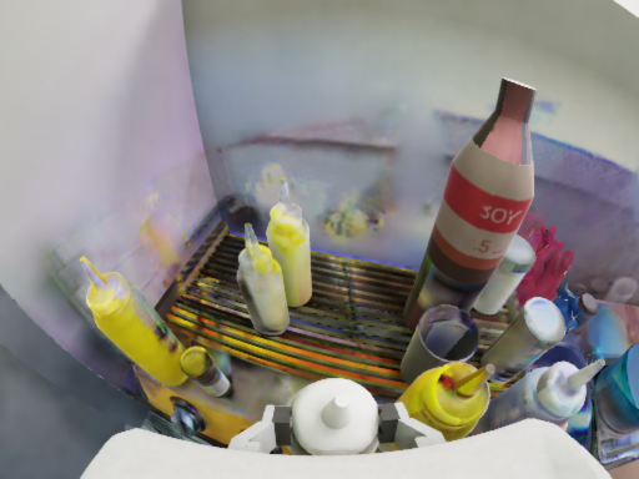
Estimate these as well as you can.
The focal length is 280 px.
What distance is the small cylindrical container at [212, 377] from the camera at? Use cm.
26.5 cm.
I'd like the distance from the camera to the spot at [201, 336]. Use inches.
14.7 in.
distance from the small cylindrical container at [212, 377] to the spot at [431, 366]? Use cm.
23.1 cm.
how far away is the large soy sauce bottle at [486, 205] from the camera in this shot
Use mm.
202 mm.
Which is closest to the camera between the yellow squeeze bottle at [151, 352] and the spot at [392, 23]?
The yellow squeeze bottle at [151, 352].
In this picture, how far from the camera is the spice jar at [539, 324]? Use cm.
22.4 cm.
